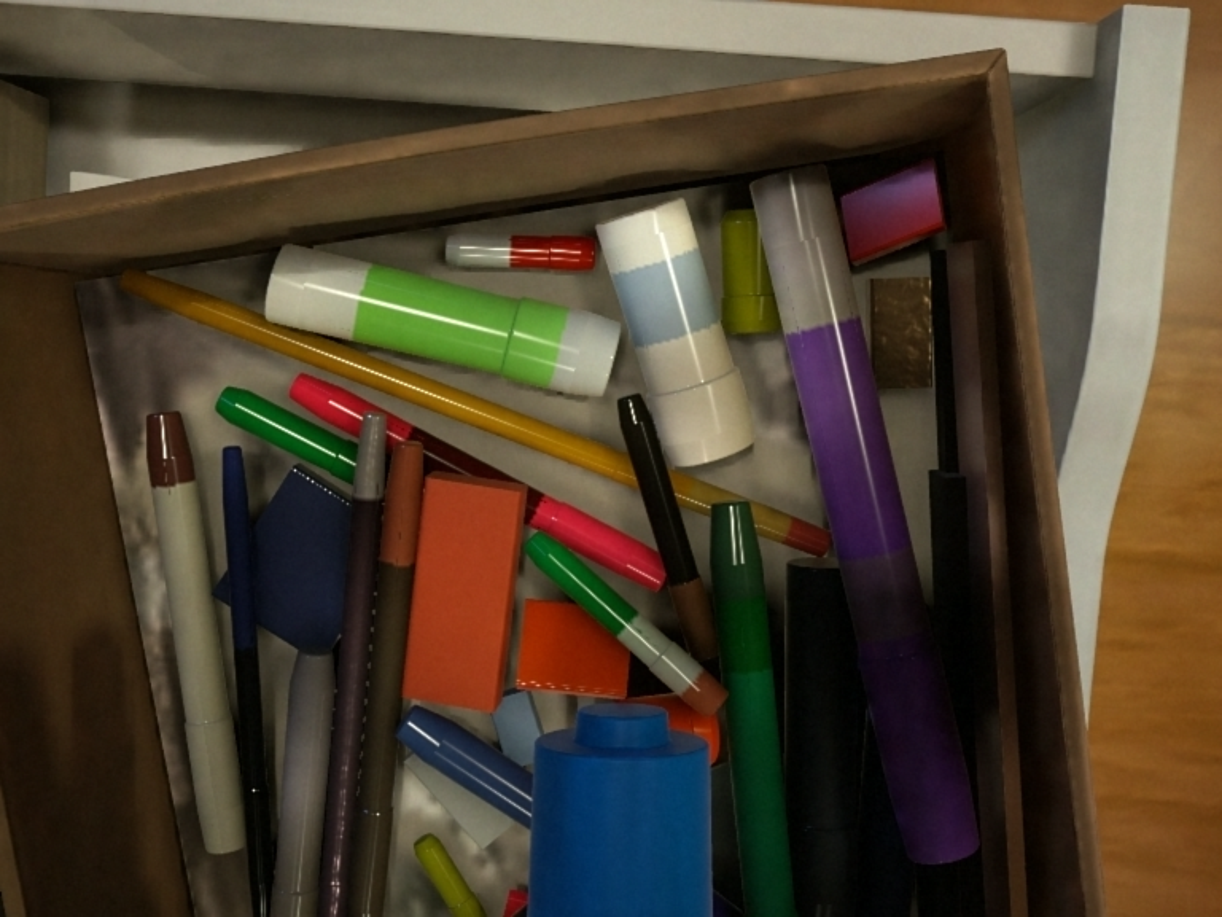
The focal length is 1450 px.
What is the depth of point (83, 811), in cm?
29.9
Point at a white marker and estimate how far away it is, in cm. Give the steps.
Pixel: (179, 562)
Opposite edges: (162, 412), (228, 853)
Size in pixels = √((228 - 162)² + (853 - 412)²) = 446 px
Actual size ≈ 10.3 cm
Depth = focal length · actual size / size in pixels = 1450 · 10.3 / 446 = 33.5 cm
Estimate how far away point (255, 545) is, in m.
0.333
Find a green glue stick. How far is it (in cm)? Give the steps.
Pixel: (338, 296)
Opposite edges: (269, 279), (613, 360)
Size in pixels = √((613 - 269)² + (360 - 279)²) = 353 px
Actual size ≈ 7.7 cm
Depth = focal length · actual size / size in pixels = 1450 · 7.7 / 353 = 31.6 cm
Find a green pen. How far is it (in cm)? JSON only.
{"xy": [264, 416], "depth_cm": 33.0}
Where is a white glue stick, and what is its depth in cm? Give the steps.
Pixel: (680, 333)
Opposite edges: (638, 210), (716, 459)
Size in pixels = √((716 - 638)² + (459 - 210)²) = 261 px
Actual size ≈ 5.7 cm
Depth = focal length · actual size / size in pixels = 1450 · 5.7 / 261 = 31.7 cm
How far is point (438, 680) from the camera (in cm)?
32.9
